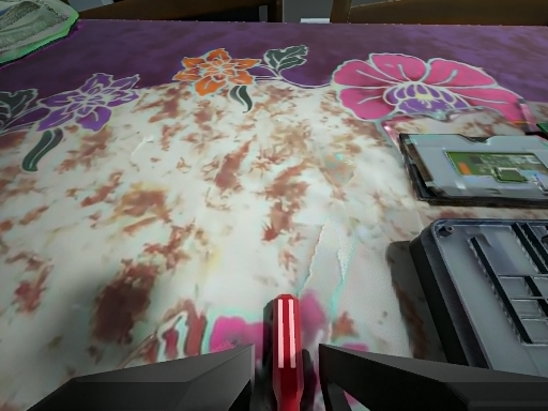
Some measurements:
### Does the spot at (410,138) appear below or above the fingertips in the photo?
Above.

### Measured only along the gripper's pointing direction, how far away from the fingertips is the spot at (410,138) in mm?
60 mm.

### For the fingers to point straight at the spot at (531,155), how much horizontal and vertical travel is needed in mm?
184 mm right, 112 mm up.

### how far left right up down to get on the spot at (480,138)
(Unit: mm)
166 mm right, 134 mm up.

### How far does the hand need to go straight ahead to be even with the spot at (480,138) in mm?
66 mm.

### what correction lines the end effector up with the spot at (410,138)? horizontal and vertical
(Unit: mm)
104 mm right, 131 mm up.

